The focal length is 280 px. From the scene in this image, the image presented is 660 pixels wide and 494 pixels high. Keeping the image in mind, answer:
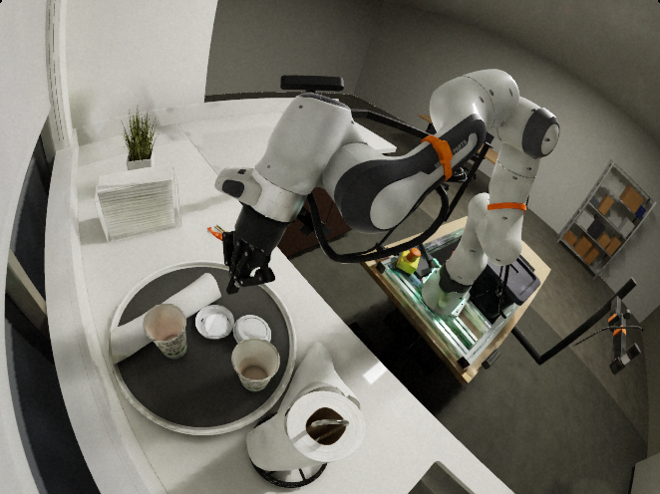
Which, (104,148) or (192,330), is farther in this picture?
(104,148)

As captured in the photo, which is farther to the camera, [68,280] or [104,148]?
[104,148]

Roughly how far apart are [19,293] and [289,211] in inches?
23.57

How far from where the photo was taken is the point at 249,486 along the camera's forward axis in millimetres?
395

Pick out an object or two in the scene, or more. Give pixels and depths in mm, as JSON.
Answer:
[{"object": "empty paper cup", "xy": [265, 363], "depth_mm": 546}, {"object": "white cup lid", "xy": [208, 323], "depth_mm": 606}, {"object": "white paper towel sheet", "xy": [202, 296], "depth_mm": 612}, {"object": "folded paper towels", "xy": [134, 201], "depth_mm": 682}, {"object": "black wire holder", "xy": [307, 482], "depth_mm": 416}]

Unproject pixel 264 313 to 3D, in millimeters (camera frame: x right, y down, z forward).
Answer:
(-162, 164, 677)

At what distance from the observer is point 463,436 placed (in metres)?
1.331

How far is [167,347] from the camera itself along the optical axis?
466 mm

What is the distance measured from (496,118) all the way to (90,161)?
1.506 meters

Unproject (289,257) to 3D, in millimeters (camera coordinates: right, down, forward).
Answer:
(-294, 76, 2053)

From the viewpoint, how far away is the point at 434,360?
4.771ft

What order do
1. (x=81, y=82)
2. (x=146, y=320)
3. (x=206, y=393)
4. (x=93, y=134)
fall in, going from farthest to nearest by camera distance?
(x=93, y=134), (x=81, y=82), (x=206, y=393), (x=146, y=320)

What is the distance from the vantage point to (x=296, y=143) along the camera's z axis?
33.0 cm

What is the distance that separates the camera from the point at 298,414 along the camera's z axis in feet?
0.858

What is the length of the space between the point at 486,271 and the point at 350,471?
816 mm

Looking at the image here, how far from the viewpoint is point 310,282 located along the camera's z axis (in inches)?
76.28

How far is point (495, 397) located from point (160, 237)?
2.167 metres

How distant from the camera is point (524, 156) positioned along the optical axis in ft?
1.666
